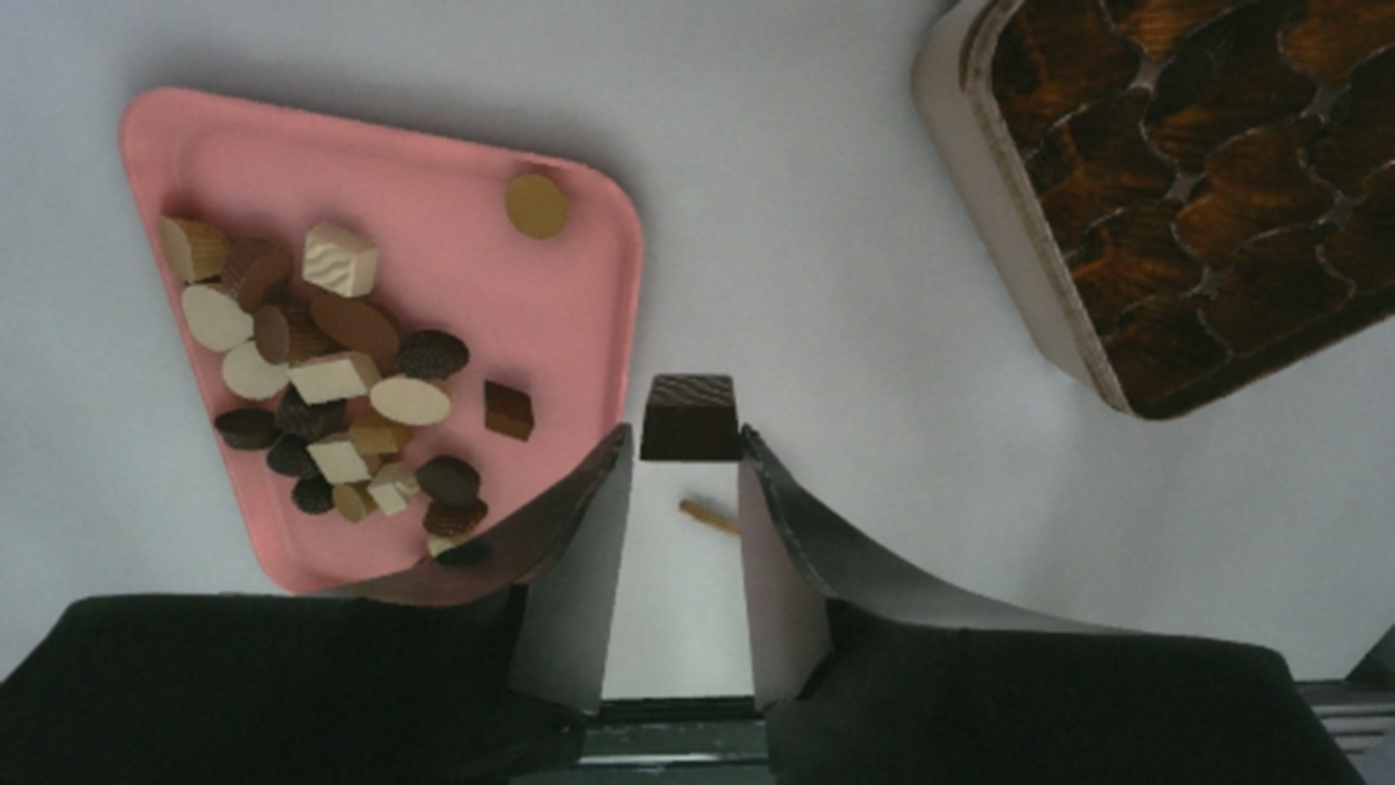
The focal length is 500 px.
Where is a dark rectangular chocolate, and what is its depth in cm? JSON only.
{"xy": [698, 418], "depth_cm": 12.7}
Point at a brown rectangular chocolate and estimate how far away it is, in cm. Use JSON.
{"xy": [499, 402], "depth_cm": 26.7}
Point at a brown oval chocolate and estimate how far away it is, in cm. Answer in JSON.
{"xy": [246, 273], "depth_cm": 22.5}
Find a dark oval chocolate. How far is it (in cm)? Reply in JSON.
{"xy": [442, 475], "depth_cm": 28.7}
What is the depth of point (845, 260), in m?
0.24
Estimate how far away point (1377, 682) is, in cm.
43.0
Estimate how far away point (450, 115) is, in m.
0.22
